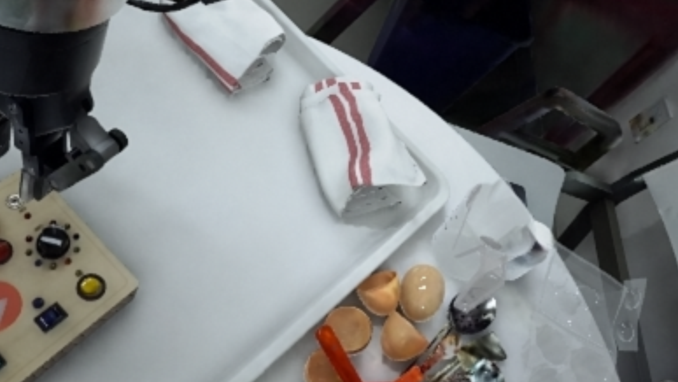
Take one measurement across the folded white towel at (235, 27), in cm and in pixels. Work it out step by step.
True span ≈ 9.3 cm
Edge pixels: (201, 59), (259, 7)
Span in the image = √((259 - 201)² + (59 - 7)²) = 78 px
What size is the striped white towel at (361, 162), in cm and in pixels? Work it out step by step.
True span ≈ 16.2 cm
Edge pixels: (318, 82), (386, 206)
Span in the image = √((386 - 318)² + (206 - 82)²) = 141 px
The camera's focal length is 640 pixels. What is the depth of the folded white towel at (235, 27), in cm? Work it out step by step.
Distance = focal length × true span / span in the image = 640 × 9.3 / 78 = 76.3 cm
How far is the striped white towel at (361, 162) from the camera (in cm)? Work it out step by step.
Distance = focal length × true span / span in the image = 640 × 16.2 / 141 = 73.5 cm
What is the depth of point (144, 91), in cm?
70.4
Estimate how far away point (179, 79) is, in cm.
73.1
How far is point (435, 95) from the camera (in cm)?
186.1
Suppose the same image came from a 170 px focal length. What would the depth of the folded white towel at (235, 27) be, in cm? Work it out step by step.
Distance = focal length × true span / span in the image = 170 × 9.3 / 78 = 20.3 cm
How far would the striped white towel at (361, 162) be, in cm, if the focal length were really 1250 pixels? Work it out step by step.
Distance = focal length × true span / span in the image = 1250 × 16.2 / 141 = 143.6 cm
